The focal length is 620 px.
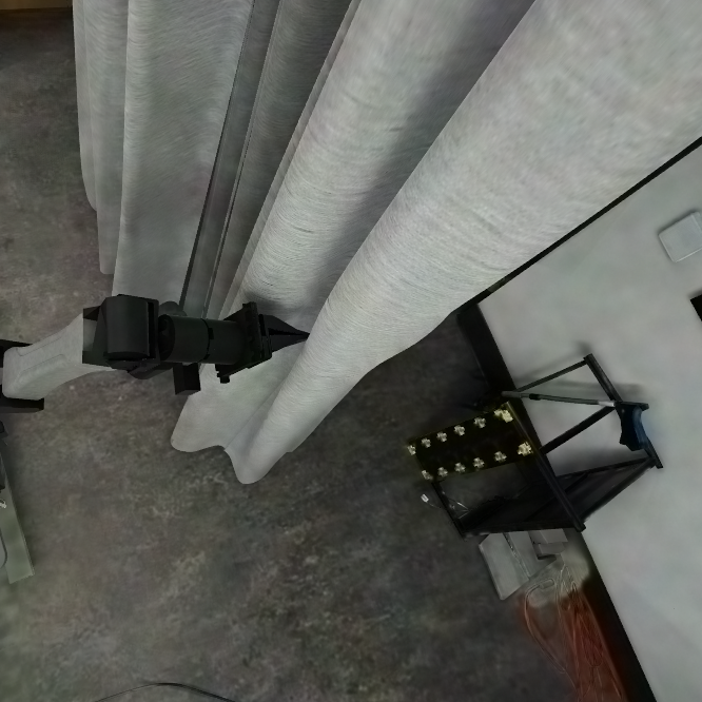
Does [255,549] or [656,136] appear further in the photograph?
[255,549]

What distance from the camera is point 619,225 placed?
169.9 centimetres

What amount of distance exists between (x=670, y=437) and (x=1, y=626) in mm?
1876

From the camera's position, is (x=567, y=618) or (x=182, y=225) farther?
(x=567, y=618)

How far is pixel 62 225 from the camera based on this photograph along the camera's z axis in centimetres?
204.1

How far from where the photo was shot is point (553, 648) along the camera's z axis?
2.192m

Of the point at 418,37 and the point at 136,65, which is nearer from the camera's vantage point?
the point at 418,37

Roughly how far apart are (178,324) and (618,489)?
4.667 ft

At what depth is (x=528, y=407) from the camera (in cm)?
225.0

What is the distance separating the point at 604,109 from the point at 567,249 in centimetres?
165.8

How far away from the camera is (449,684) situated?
2.039 meters

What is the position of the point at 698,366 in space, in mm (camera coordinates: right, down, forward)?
(871, 32, 1618)

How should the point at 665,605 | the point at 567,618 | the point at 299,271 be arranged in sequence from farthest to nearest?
1. the point at 567,618
2. the point at 665,605
3. the point at 299,271

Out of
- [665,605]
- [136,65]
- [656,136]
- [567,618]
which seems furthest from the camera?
[567,618]

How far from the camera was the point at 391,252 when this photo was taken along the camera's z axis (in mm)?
532

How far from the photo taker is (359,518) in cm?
209.7

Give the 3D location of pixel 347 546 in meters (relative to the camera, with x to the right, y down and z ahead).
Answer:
(-0.017, 0.623, 2.055)

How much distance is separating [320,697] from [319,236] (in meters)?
1.669

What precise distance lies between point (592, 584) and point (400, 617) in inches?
26.82

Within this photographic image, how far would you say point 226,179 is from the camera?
128.5 cm

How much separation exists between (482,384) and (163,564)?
1.292m

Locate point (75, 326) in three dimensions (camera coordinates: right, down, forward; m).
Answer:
(-0.323, -0.030, 0.709)

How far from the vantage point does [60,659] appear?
170.2 cm
